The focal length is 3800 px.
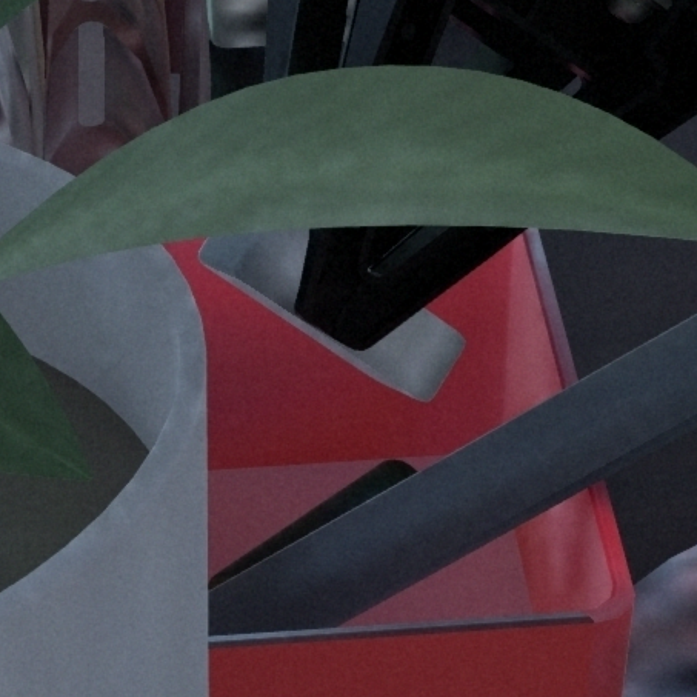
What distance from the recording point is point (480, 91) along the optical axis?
10.98 inches

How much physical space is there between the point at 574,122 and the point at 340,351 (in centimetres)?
35.5

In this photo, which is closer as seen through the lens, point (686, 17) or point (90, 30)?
point (686, 17)

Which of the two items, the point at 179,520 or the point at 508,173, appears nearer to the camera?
the point at 508,173

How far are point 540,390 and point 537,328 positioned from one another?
1.1cm

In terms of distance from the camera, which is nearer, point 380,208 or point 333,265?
point 380,208

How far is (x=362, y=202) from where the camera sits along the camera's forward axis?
26.7cm

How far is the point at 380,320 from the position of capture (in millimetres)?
610

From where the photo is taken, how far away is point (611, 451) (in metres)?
0.583

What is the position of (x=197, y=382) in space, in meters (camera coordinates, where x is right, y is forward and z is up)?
(-0.017, 0.420, -0.004)

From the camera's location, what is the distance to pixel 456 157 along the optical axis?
0.270 m

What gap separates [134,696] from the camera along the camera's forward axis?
408mm

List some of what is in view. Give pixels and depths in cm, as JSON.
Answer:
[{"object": "dark grey bar", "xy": [319, 593], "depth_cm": 60.1}]

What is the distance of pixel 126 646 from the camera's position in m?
0.403

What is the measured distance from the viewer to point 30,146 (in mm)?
756

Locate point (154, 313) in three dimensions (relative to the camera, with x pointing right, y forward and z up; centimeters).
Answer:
(-2.3, 44.8, 0.4)

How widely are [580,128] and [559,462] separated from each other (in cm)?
32.3

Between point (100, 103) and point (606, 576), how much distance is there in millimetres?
194
